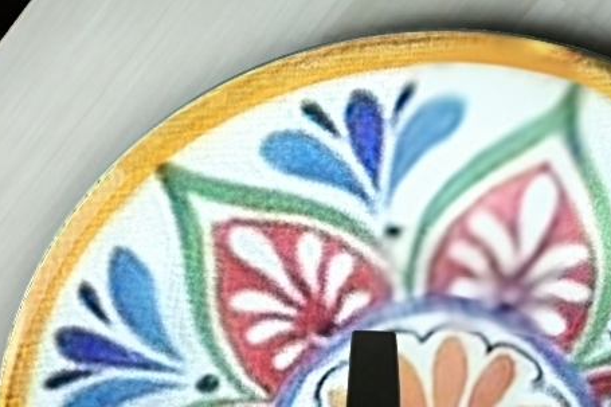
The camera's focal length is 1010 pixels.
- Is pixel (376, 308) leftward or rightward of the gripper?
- left
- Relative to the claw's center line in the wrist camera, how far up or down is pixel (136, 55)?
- 3.7 centimetres up
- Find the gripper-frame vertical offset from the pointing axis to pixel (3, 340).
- 5.3 centimetres down
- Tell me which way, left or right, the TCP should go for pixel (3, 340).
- left
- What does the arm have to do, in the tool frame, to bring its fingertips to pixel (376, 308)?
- 2.5 centimetres left, then 3.7 centimetres down, then 13.0 centimetres forward
